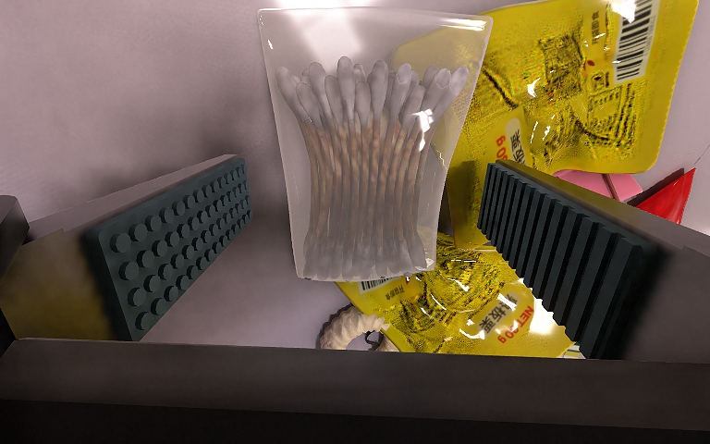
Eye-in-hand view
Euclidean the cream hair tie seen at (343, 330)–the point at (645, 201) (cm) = 17.0
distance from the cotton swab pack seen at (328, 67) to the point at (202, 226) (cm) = 5.8
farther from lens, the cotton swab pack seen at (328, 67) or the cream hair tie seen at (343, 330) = cream hair tie
